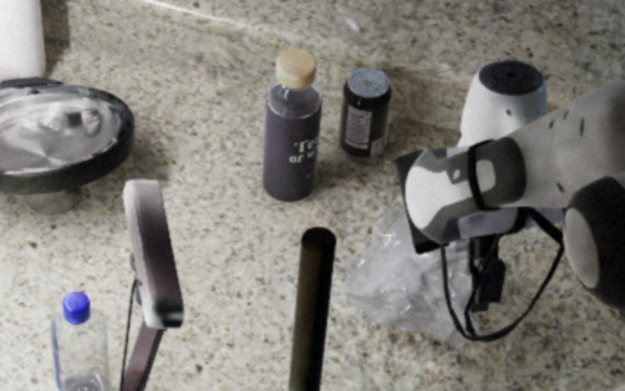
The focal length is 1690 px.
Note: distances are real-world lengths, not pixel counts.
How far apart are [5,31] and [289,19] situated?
380 mm

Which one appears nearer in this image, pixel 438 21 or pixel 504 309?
pixel 504 309

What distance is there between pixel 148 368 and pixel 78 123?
2.152 feet

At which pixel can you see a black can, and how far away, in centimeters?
(360,99), 221.2 centimeters

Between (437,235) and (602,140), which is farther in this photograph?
(437,235)

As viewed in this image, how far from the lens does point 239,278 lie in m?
2.153

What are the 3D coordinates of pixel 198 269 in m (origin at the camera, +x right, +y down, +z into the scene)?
(-0.146, 0.094, 2.159)

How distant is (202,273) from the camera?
84.84 inches

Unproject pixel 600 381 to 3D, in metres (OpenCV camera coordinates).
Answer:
(0.357, 0.230, 2.078)

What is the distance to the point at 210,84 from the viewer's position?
7.793 feet

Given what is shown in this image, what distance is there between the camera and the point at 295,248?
2190 mm

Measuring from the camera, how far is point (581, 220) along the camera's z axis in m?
1.366

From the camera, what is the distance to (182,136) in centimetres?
230.8

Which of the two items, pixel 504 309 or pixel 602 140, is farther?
pixel 504 309

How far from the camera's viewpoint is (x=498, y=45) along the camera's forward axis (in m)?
2.292

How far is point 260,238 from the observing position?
2.198 metres

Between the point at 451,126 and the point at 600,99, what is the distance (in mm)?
884

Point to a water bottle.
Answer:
(90,390)

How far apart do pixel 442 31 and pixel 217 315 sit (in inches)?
20.22
